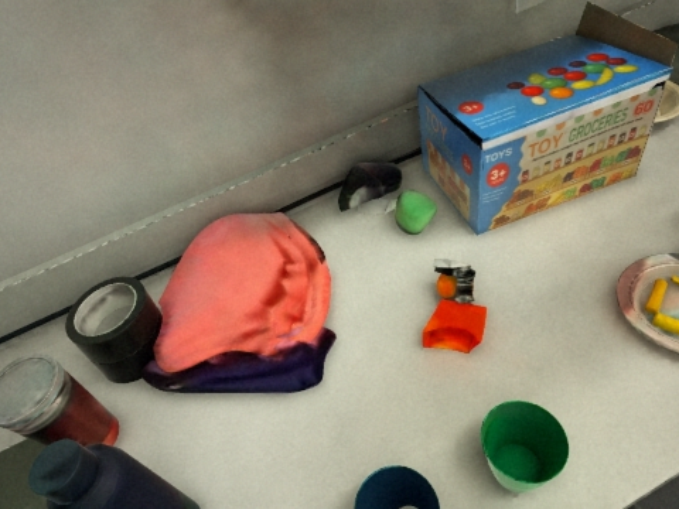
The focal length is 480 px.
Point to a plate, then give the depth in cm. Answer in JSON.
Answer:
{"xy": [633, 286], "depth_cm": 62.4}

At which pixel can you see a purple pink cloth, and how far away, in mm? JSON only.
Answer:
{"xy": [272, 369], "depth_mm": 627}

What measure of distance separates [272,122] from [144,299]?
0.332 meters

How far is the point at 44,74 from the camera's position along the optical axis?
58.2 cm

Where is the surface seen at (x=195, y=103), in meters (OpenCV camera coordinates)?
(-0.207, -0.217, 0.685)

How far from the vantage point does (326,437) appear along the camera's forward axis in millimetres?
578

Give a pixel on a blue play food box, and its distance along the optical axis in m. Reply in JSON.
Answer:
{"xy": [492, 126], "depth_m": 0.634}

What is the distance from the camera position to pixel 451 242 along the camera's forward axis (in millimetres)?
748

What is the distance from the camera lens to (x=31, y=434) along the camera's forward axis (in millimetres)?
525

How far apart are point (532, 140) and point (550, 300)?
0.218 m

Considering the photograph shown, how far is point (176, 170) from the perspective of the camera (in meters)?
0.737

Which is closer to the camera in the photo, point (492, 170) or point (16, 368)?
point (16, 368)

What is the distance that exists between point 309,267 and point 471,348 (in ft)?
0.906

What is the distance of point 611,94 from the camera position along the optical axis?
2.084ft

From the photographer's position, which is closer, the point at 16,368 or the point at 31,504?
the point at 16,368

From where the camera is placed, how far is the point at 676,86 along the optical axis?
841 mm

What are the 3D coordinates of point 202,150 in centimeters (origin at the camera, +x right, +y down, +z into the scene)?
(-21.2, -16.1, 73.5)

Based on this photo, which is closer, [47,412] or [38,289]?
[47,412]

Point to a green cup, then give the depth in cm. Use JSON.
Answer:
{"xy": [535, 437], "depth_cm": 50.9}

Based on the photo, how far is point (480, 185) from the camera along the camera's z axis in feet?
2.212

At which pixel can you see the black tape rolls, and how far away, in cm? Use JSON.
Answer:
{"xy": [115, 372], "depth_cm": 66.1}

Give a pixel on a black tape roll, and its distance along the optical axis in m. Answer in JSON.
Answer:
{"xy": [92, 347], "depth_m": 0.618}

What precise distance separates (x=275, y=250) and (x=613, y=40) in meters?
0.601
